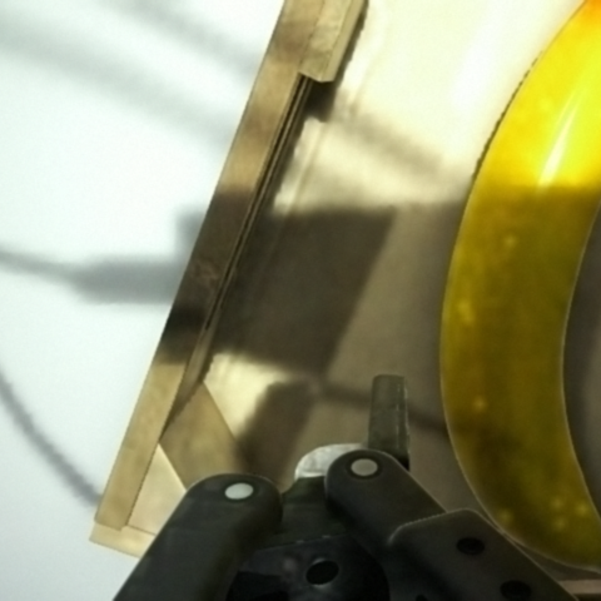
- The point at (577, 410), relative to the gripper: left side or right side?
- Right
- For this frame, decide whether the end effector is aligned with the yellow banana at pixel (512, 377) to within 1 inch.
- Yes
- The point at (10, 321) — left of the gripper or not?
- Yes
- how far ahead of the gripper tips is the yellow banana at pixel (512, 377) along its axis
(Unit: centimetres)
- 3.8 centimetres
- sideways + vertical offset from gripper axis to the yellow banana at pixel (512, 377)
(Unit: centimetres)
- Left by 0.2 centimetres; down by 1.1 centimetres
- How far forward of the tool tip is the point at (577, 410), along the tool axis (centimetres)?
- 7.5 centimetres
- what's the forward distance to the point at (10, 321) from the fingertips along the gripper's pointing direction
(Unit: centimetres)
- 7.9 centimetres
